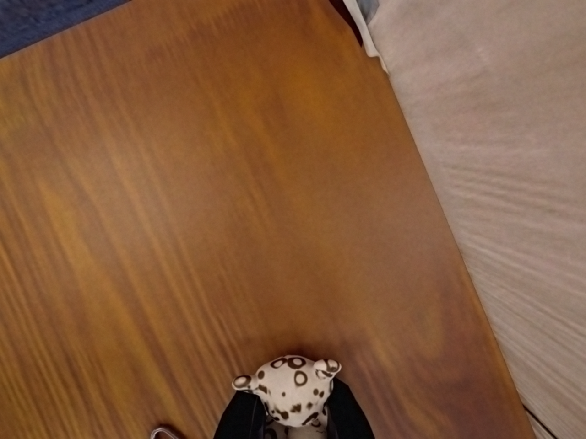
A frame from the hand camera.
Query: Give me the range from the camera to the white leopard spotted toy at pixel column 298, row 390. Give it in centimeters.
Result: I'd say 12.2 cm.
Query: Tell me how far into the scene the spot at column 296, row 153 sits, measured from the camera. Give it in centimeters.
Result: 15.9 cm, roughly.
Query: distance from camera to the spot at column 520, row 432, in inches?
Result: Roughly 6.5 in from the viewpoint.
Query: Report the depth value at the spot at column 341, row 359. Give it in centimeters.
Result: Depth: 16.3 cm.
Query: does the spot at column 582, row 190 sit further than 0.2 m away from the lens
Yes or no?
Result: No
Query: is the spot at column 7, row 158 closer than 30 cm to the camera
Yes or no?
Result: Yes
